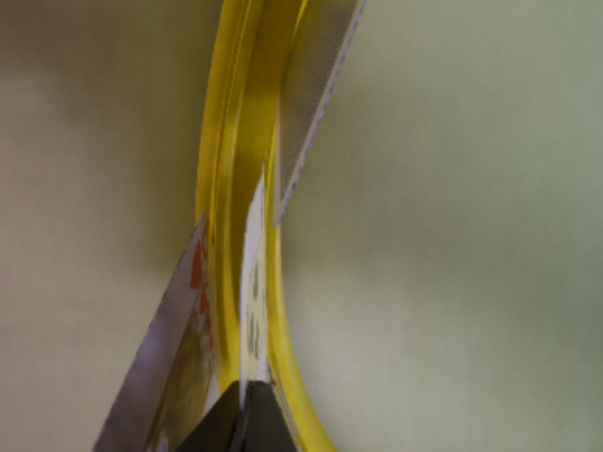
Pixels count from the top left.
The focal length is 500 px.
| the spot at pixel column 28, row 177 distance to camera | 6.3 inches |
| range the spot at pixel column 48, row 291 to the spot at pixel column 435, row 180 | 5.7 inches |
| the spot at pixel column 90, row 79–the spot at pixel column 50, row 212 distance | 1.9 inches |
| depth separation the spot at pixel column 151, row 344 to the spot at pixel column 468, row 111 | 3.1 inches |
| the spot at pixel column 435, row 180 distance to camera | 6.8 inches |
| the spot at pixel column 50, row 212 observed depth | 6.6 inches |
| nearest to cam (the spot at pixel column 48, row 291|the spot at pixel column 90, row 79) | the spot at pixel column 90, row 79 |
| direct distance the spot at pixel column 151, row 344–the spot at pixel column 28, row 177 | 4.2 inches |
